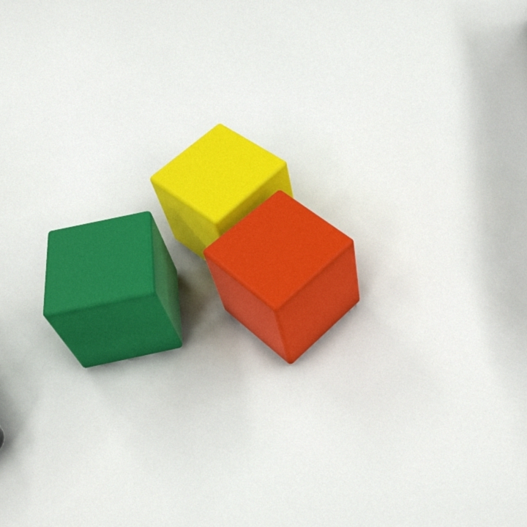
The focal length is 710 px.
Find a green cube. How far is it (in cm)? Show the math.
Pixel: (125, 311)
Edges: (95, 221), (123, 360)
Size in pixels = √((123 - 95)² + (360 - 221)²) = 142 px
Physical size ≈ 6.8 cm
Distance from the camera = focal length × physical size / size in pixels = 710 × 6.8 / 142 = 34.0 cm
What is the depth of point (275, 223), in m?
0.328
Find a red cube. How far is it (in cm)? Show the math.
Pixel: (307, 272)
Edges: (239, 221), (335, 323)
Size in pixels = √((335 - 239)² + (323 - 221)²) = 140 px
Physical size ≈ 6.7 cm
Distance from the camera = focal length × physical size / size in pixels = 710 × 6.7 / 140 = 34.0 cm
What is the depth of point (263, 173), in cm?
34.8
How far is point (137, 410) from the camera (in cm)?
33.2
